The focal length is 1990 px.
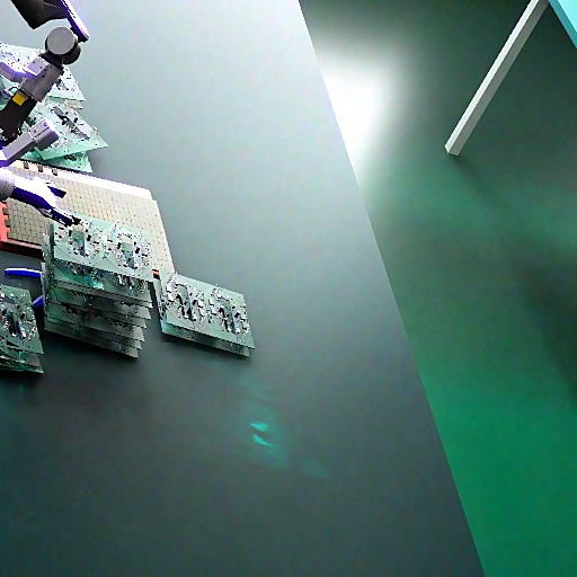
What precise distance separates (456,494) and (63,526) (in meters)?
0.92

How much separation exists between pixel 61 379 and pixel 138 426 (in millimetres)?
168

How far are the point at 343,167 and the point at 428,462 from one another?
102.1 cm

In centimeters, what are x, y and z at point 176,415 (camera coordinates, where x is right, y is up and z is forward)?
(-21.2, -24.0, 376.6)

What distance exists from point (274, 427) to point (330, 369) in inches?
11.16

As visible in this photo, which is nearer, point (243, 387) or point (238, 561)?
point (238, 561)

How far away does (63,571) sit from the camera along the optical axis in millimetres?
3312

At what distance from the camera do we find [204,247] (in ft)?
13.95

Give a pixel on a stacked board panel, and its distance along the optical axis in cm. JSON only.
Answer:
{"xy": [142, 241], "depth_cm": 384.6}

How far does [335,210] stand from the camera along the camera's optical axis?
4.61 meters

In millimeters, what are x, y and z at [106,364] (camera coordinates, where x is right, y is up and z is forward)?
(-346, -145, 3792)

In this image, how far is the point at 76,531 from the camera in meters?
3.40

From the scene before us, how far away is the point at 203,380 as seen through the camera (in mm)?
3887

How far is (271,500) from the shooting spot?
369.2cm

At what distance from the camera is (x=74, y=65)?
4600 millimetres

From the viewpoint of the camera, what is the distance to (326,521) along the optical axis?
3717 mm

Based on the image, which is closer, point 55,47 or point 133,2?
point 55,47

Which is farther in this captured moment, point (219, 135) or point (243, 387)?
point (219, 135)
